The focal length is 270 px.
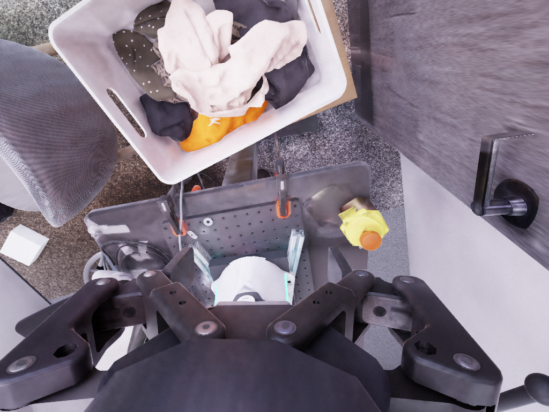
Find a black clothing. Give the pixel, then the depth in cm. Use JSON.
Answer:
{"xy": [172, 126], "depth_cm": 56.8}

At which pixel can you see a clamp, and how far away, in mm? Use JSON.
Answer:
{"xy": [280, 169], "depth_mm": 548}

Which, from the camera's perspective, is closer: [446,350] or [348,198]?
[446,350]

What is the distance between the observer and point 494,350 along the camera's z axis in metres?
0.998

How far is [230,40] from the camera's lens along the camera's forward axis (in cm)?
44.3

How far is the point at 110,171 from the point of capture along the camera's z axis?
861 millimetres

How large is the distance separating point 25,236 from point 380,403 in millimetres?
2029

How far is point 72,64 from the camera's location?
1.384 ft

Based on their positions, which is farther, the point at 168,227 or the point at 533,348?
the point at 533,348

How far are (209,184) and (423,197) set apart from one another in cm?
104.5

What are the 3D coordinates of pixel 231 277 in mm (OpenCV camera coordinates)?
(-88, 145, 556)

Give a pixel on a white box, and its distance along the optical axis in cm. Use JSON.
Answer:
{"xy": [23, 247], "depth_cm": 154.9}

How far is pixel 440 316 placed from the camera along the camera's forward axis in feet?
0.315

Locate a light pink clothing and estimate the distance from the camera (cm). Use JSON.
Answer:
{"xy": [200, 42], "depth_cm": 43.4}

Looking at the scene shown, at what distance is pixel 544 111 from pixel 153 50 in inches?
25.19

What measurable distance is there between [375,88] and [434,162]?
421mm

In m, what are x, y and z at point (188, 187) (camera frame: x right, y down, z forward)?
(-0.457, -0.098, 1.455)

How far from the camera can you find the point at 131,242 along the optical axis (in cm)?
60.9

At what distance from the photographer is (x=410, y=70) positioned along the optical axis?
27.19 inches

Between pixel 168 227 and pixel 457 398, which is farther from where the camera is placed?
pixel 168 227

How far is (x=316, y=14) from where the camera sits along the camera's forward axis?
0.426m
